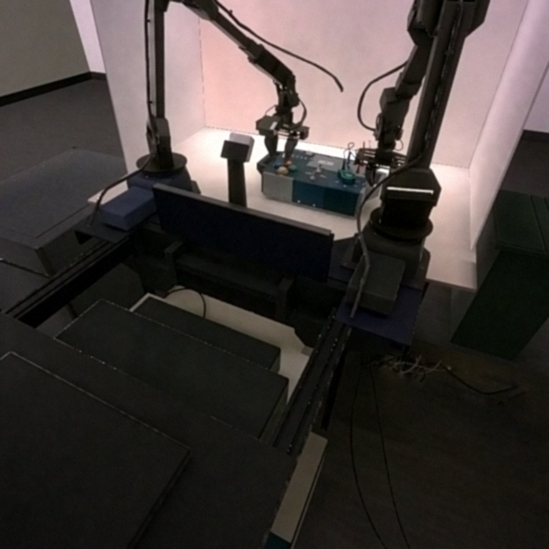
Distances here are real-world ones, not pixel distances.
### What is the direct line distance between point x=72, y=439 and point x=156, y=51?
721 mm

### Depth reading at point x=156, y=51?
722 mm

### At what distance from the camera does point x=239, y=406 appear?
546 mm

